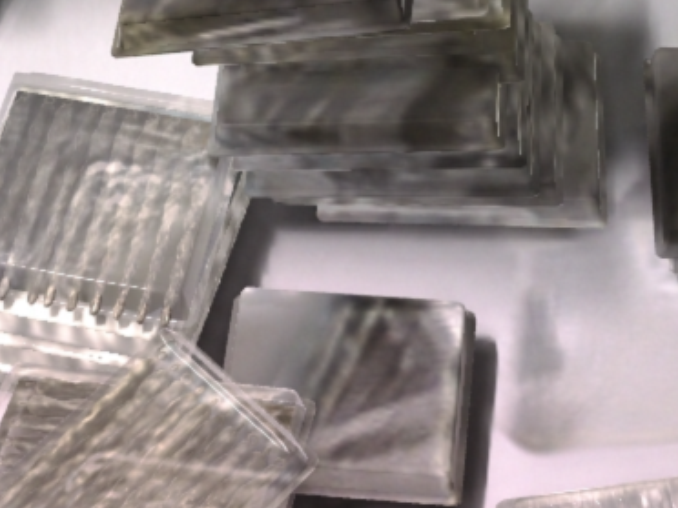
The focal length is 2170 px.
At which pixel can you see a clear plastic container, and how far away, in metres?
(121,221), 1.255 metres

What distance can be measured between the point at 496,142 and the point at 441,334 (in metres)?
0.115

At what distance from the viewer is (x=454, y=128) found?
1.245m

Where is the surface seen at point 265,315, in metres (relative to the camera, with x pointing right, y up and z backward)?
(-0.042, -0.036, -1.255)

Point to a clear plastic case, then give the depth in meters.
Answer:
(410, 445), 1.199 meters

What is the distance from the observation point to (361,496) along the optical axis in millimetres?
1201

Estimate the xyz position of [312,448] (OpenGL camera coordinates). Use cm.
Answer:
(-1.4, -10.7, -119.9)

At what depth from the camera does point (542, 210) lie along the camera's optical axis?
1344 millimetres

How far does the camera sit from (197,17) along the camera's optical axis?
116.5cm

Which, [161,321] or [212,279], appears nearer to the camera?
[161,321]

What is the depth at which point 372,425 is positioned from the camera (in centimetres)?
120.8

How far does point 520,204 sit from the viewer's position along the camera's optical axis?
52.19 inches

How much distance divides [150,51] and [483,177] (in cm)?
22.8

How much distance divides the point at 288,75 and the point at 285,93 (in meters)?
0.015

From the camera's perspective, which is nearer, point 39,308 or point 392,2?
point 392,2

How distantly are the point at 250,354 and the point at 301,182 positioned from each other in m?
0.122

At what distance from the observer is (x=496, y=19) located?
1.226m

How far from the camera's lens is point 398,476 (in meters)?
1.192
